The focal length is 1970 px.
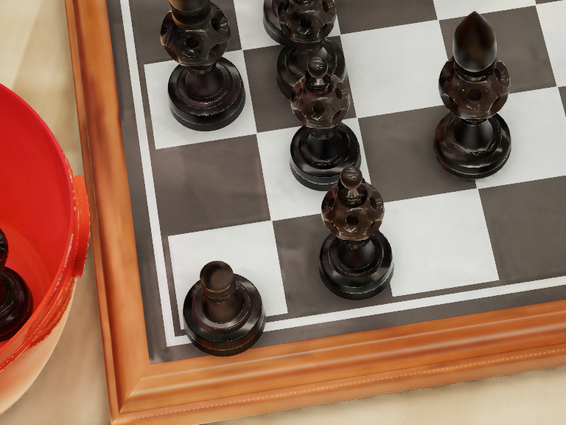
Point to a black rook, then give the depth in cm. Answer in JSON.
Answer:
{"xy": [207, 78], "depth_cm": 75.7}

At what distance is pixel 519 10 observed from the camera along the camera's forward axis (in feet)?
2.59

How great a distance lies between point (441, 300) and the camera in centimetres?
73.0

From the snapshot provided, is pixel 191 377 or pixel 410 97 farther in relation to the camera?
pixel 410 97

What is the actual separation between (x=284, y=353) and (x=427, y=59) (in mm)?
139

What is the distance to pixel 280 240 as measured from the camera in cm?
74.6

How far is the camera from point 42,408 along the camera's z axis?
741 millimetres

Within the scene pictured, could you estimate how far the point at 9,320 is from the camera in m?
0.74

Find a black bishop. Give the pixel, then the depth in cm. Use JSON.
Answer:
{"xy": [470, 118], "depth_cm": 71.7}

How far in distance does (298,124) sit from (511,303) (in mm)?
112

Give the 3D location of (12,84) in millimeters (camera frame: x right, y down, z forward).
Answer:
(-112, -53, 811)

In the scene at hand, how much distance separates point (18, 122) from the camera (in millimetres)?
726

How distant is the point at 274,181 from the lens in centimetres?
75.8

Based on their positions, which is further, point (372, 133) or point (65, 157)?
point (372, 133)

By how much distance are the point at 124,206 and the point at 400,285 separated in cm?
11.1

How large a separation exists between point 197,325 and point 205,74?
10.1 cm

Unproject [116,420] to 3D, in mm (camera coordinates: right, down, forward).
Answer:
(-61, 76, 720)

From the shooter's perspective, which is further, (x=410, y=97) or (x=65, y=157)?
(x=410, y=97)

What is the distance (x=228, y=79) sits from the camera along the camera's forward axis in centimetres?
76.7
